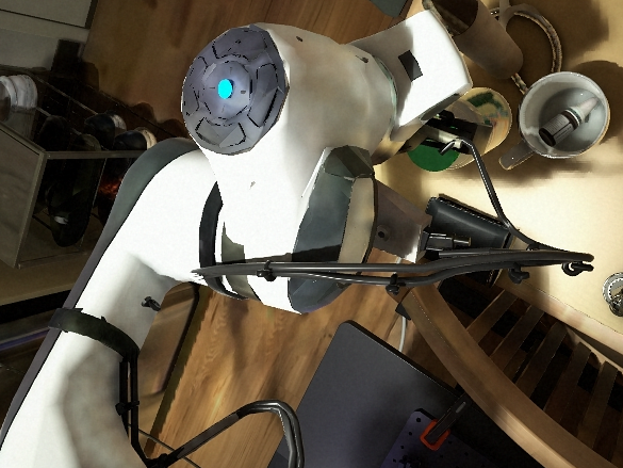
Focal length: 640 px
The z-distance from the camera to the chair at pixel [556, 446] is 731 millimeters.
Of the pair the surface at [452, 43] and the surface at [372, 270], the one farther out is the surface at [452, 43].
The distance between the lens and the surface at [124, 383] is 405 millimeters.
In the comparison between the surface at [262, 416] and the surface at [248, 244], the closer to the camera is the surface at [248, 244].
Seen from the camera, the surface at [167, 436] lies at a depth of 2182 millimeters.
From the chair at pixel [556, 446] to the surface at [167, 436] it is 1705 millimeters.
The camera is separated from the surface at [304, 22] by 1765 millimeters.
